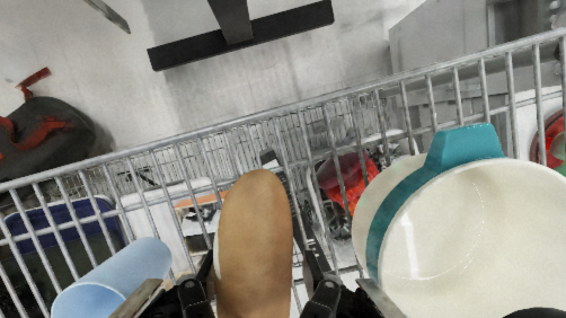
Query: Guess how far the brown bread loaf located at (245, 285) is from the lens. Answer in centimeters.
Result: It's roughly 13.5 cm from the lens.
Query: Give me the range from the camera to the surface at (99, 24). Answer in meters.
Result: I'd estimate 0.801 m.
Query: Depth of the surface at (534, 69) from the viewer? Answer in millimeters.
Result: The camera is 195 mm from the surface at (534, 69).
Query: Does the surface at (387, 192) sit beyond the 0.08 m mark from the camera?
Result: yes
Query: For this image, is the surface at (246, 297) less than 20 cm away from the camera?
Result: yes
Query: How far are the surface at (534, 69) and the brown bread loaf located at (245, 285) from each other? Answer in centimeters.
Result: Around 26.0 cm, point to point.
